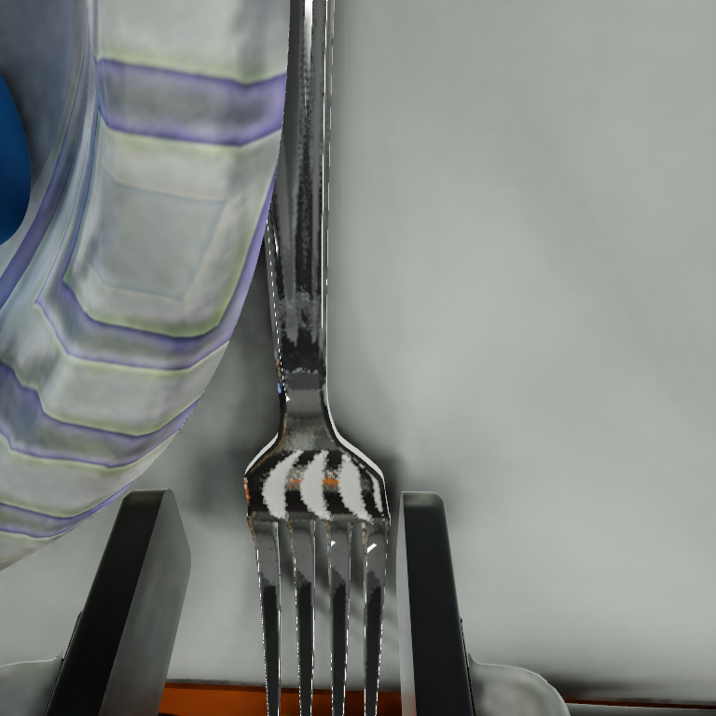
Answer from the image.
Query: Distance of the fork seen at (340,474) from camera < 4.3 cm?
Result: No
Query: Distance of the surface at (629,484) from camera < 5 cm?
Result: No
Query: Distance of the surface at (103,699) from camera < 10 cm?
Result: Yes
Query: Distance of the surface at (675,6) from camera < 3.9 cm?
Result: No
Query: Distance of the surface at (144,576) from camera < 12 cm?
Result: Yes
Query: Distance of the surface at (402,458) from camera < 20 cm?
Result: Yes
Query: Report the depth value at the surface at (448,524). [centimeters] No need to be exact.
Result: 12 cm
